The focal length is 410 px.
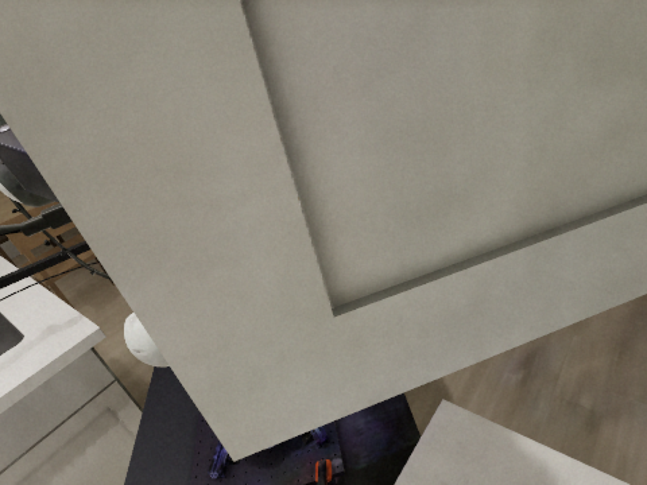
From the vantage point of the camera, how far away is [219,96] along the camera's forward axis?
0.339ft

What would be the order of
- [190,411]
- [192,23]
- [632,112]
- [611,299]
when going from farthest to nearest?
[190,411] → [611,299] → [632,112] → [192,23]

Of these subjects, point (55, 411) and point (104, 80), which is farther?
point (55, 411)

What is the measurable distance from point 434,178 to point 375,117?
3.1cm

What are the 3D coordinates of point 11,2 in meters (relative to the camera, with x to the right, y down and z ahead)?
(-0.061, -0.048, 0.086)

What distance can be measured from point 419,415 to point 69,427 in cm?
126.4

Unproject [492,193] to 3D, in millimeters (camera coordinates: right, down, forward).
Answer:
(61, -18, 144)

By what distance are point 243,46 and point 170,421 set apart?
1050mm

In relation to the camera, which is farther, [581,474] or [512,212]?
[581,474]

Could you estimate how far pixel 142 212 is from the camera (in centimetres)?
11.3

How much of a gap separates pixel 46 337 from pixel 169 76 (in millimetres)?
1362

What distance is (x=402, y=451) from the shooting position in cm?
77.6

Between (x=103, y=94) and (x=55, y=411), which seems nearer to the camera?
(x=103, y=94)

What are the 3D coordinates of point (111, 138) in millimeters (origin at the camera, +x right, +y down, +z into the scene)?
(-50, -25, 103)

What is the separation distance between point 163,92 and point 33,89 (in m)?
0.026

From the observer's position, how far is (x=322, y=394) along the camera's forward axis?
16.7 cm

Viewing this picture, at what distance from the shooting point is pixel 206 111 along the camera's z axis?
0.343 ft

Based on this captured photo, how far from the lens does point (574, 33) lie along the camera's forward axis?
0.397 ft

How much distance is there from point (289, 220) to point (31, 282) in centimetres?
170.0

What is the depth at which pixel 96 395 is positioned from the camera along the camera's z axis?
51.56 inches

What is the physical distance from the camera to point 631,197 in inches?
6.38

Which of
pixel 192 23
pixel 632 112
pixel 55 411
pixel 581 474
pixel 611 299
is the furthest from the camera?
pixel 55 411

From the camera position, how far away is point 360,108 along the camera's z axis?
4.62 inches
